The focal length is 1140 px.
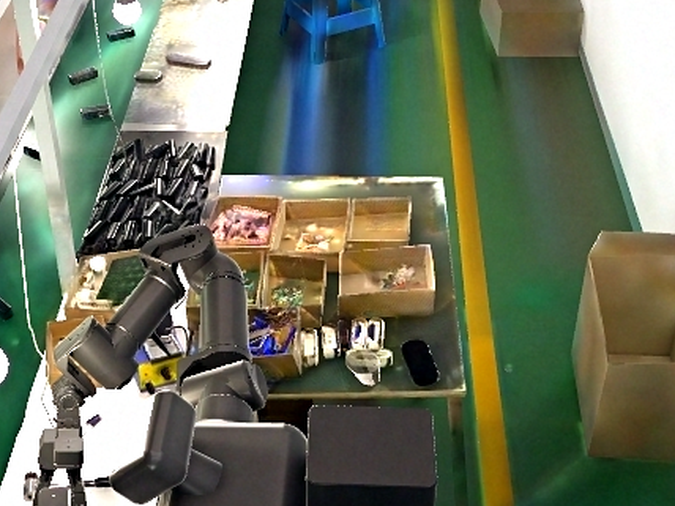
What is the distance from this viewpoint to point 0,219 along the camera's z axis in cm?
307.0

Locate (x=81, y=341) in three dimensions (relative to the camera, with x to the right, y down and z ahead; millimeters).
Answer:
(-441, 153, 1938)

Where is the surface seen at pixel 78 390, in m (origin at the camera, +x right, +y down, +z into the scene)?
(-0.456, 0.242, 1.979)

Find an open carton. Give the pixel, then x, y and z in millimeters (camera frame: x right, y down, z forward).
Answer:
[641, 393], at (836, 387, 3242)

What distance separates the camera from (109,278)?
2.756 m

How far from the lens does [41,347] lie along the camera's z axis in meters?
2.668

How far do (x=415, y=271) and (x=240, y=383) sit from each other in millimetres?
1061

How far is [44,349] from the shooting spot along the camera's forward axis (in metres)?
2.664

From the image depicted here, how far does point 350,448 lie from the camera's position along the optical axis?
1621mm

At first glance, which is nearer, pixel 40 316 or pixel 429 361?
pixel 429 361

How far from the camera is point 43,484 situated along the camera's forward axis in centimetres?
201.9

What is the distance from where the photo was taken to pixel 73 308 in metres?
2.673

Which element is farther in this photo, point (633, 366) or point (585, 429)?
point (585, 429)

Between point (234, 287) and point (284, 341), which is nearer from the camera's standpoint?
point (234, 287)

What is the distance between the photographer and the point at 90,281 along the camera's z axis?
2.807m

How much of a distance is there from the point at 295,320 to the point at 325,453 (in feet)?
3.511

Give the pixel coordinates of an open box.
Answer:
(352, 281)

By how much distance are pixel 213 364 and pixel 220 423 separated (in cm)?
17.7

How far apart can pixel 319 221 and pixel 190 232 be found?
3.216 ft
